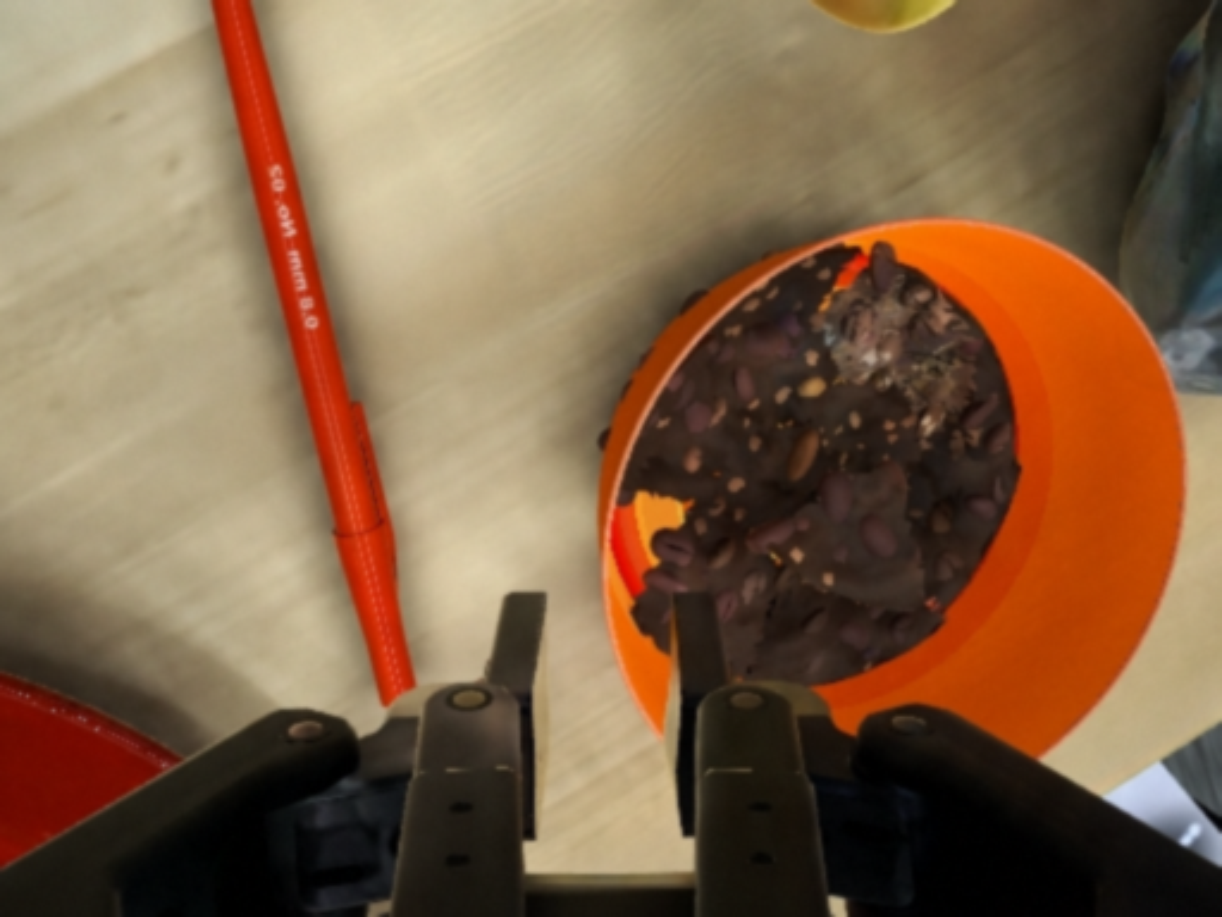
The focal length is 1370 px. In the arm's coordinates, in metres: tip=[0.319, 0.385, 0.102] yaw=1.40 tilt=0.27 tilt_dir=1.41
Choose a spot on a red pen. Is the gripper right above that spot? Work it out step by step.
Red pen: pixel (268, 161)
Where the gripper would land: (507, 497)
Error right in the image ≈ -0.043 m
Error up in the image ≈ 0.070 m
Image right, in the arm's axes = (cos(yaw), sin(yaw)) = (cos(1.40), sin(1.40)) = (0.170, 0.985)
Image up, in the arm's axes = (-sin(yaw), cos(yaw)) = (-0.985, 0.170)
Move = error right × image right + error up × image up = -0.043 × (0.170, 0.985) + 0.070 × (-0.985, 0.170) = (-0.076, -0.030) m
New position = tip + move = (0.319, 0.385) + (-0.076, -0.030) = (0.243, 0.355) m
Length of the move = √((-0.076)² + (-0.030)²) = 0.082 m
Lined up (within 0.02 m)? 0.082 ≥ 0.02, so no
